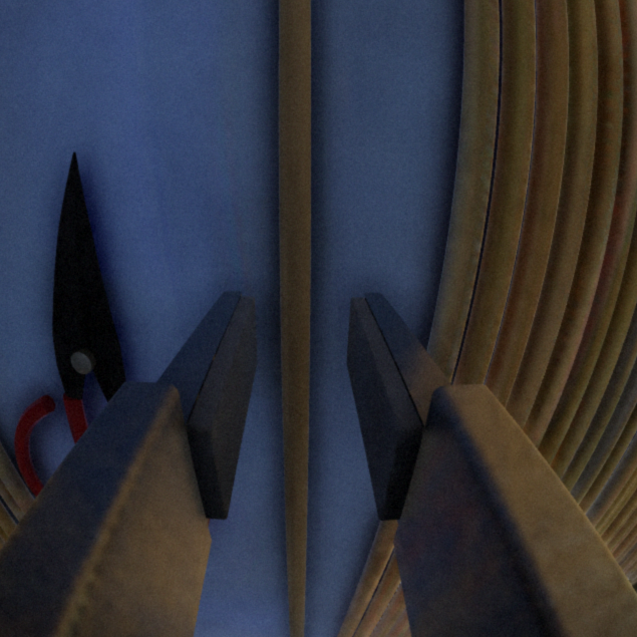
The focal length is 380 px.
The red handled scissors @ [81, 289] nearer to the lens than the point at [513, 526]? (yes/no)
No
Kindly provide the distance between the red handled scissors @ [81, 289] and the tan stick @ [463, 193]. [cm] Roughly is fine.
11
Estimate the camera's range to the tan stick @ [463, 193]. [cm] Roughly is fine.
9
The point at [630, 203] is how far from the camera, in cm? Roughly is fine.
9
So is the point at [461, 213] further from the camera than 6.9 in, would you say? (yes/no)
No
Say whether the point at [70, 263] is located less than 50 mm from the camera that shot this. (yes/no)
No
